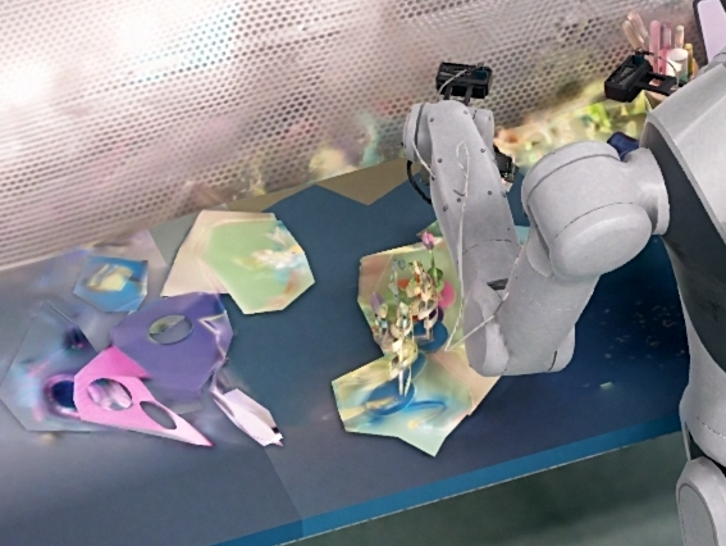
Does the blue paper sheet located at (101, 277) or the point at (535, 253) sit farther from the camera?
The blue paper sheet located at (101, 277).
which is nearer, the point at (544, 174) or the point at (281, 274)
The point at (544, 174).
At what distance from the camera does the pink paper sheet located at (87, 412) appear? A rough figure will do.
Approx. 4.3 m.
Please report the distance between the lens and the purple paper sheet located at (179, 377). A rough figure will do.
Approx. 4.3 m.
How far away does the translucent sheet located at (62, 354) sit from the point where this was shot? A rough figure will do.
Approx. 4.4 m.
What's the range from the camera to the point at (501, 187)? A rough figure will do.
Approx. 4.2 m.
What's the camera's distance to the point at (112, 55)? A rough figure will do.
Approx. 4.4 m.
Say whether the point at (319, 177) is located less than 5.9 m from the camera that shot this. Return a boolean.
True
